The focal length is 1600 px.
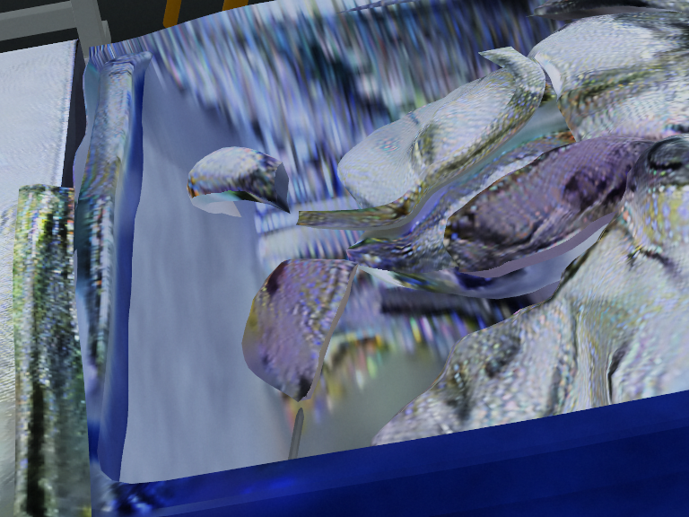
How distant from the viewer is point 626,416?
54.0cm

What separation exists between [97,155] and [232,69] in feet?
0.50

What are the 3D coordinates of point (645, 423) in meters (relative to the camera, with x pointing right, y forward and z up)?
(0.100, 0.535, -0.055)

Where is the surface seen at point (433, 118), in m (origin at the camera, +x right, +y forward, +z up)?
(0.048, 0.858, 0.075)

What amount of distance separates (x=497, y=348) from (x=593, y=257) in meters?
0.06

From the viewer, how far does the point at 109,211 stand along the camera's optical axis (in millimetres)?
731

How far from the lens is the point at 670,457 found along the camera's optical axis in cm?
53.9

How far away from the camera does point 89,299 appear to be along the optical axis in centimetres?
66.3

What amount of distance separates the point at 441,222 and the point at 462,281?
0.04m

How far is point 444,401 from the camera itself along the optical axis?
70.8cm

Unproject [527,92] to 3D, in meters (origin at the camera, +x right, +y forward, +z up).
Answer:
(0.093, 0.820, 0.085)

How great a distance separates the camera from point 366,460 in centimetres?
53.9

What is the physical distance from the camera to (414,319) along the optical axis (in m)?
0.80

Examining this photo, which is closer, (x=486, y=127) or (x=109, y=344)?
(x=109, y=344)

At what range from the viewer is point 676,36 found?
2.735 ft

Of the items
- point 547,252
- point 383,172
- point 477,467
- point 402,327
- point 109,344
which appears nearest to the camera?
point 477,467

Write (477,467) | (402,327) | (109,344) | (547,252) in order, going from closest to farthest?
1. (477,467)
2. (109,344)
3. (547,252)
4. (402,327)

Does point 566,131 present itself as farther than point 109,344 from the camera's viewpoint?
Yes

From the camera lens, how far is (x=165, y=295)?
783 mm

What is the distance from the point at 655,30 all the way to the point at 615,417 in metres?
0.36

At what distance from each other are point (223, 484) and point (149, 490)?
0.085ft

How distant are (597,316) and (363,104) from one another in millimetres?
305

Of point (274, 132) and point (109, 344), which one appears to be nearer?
point (109, 344)
